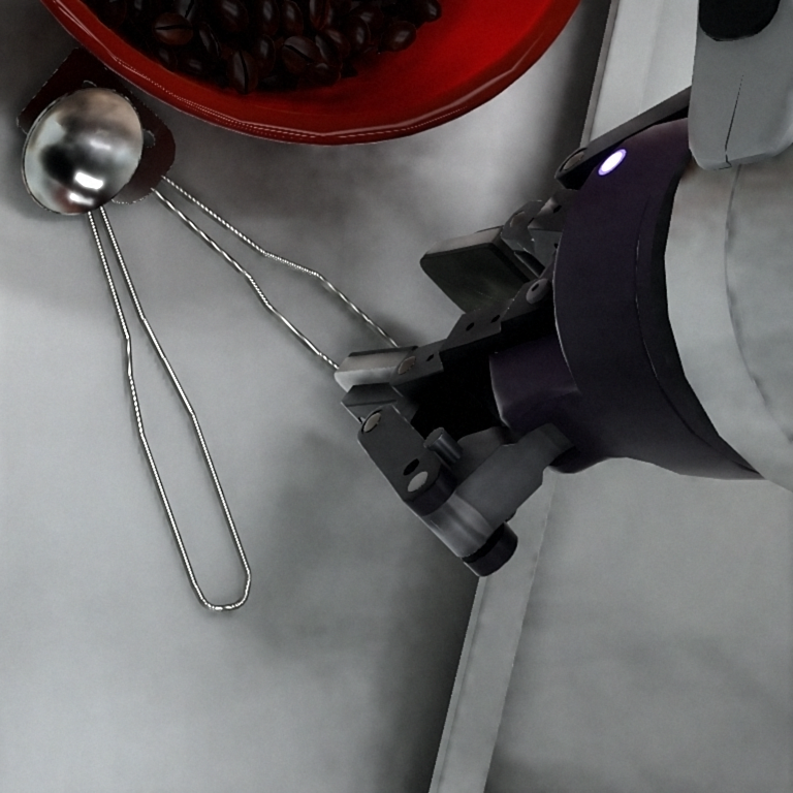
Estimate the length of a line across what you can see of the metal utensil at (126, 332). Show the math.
Real size ≈ 11.9 cm
Opposite edges: (68, 93), (185, 570)
Apparent size = sqrt((185 - 68)^2 + (570 - 93)^2) = 491 px
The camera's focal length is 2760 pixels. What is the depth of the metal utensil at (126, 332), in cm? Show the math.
Depth = focal length * real size / apparent size = 2760 * 11.9 / 491 = 66.9 cm
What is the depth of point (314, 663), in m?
0.681
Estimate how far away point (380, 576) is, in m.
0.691
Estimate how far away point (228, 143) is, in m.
0.696
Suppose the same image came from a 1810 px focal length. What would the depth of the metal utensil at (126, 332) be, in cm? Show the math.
Depth = focal length * real size / apparent size = 1810 * 11.9 / 491 = 43.9 cm
